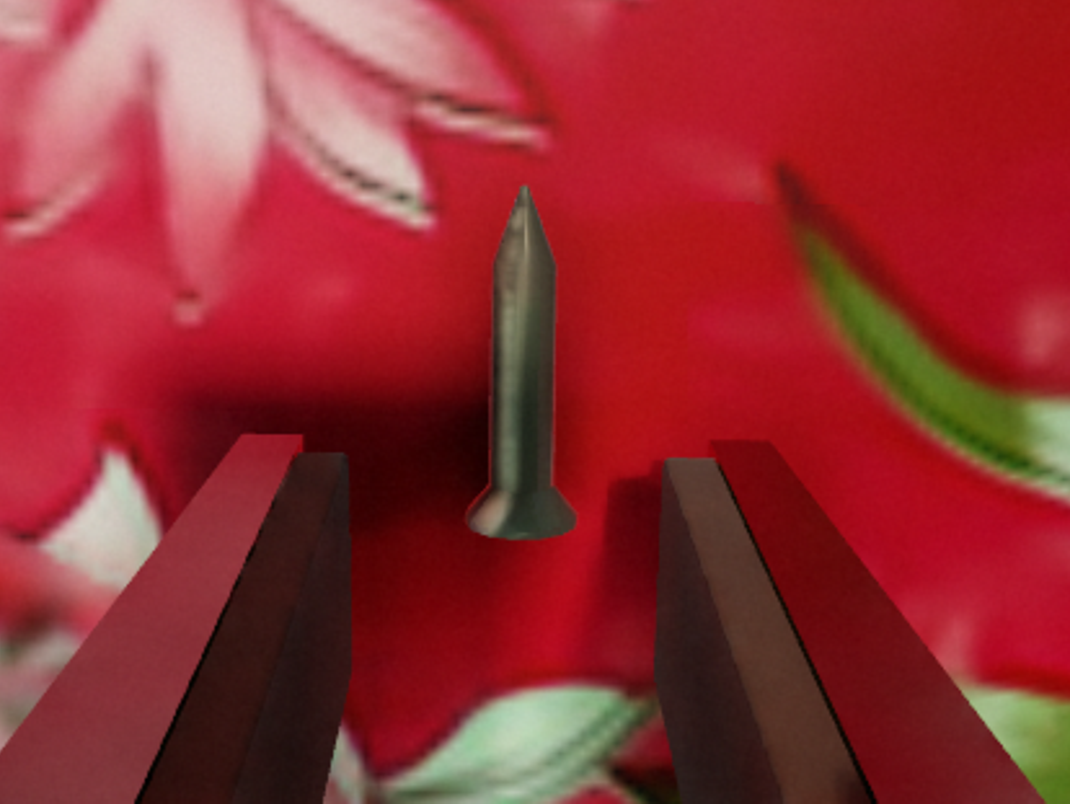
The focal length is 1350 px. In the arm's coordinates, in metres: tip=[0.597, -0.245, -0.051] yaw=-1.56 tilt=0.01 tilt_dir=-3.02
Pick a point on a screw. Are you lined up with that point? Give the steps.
Screw: at (528, 259)
Going straight down, the gripper lands at: (504, 502)
Offset right in the image ≈ 0.001 m
Offset up in the image ≈ 0.017 m
Image right, in the arm's axes = (cos(yaw), sin(yaw)) = (cos(-1.56), sin(-1.56)) = (0.011, -1.000)
Image up, in the arm's axes = (-sin(yaw), cos(yaw)) = (1.000, 0.011)
Move = offset right × image right + offset up × image up = 0.001 × (0.011, -1.000) + 0.017 × (1.000, 0.011) = (0.017, -0.001) m
New position = tip + move = (0.597, -0.245) + (0.017, -0.001) = (0.614, -0.246) m
Length of the move = √(0.017² + (-0.001)²) = 0.017 m
Lined up (within 0.02 m)? 0.017 < 0.02, so yes
